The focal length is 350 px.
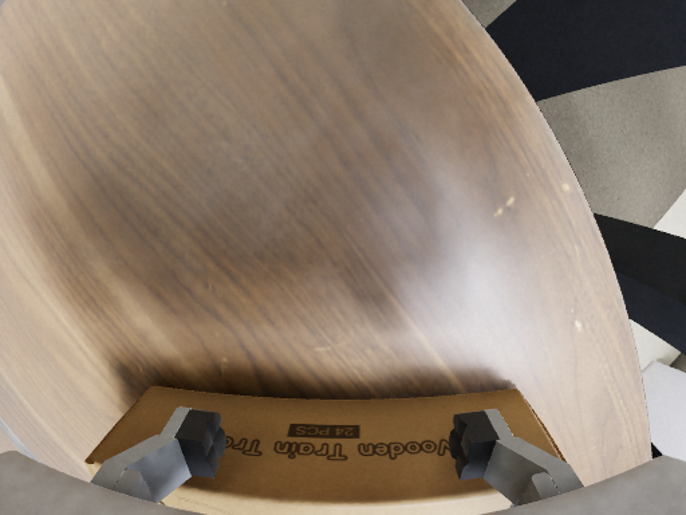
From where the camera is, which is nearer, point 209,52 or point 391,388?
point 209,52

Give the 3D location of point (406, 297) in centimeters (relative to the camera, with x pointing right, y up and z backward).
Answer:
(2.9, -1.8, -15.6)

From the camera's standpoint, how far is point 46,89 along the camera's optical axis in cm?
12.7

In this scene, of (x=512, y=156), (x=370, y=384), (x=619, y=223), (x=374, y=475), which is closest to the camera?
(x=374, y=475)

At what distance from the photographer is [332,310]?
0.517 ft

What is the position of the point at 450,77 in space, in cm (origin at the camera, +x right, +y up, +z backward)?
(4.6, 7.7, -13.1)

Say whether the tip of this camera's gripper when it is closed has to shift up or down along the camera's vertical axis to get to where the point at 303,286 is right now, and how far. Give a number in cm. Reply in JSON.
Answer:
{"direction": "up", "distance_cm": 4.5}

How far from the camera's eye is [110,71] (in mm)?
127

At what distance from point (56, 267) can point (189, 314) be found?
9.1cm

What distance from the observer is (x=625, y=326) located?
163mm

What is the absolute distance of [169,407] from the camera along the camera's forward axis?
149 mm

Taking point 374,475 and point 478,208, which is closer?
point 374,475

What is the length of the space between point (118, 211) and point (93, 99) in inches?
2.36

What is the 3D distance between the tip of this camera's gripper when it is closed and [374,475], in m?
0.03

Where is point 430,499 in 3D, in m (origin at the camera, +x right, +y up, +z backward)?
(0.032, -0.088, -0.103)

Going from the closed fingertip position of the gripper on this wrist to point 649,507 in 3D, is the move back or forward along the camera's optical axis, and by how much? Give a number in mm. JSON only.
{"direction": "back", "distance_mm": 66}

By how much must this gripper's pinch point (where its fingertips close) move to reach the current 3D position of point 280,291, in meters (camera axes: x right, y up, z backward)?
(-0.026, 0.042, -0.048)

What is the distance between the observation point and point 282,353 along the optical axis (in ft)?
0.54

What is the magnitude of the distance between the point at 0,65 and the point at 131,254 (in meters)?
0.17

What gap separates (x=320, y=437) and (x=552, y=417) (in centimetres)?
15.1

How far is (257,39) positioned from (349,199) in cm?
8.2

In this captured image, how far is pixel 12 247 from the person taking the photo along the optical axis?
0.15 m

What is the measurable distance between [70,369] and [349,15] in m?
0.26

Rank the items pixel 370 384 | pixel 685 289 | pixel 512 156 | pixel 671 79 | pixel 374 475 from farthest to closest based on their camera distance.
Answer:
pixel 671 79 → pixel 685 289 → pixel 370 384 → pixel 512 156 → pixel 374 475

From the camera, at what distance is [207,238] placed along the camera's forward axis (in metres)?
0.15

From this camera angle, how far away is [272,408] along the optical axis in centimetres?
15.7
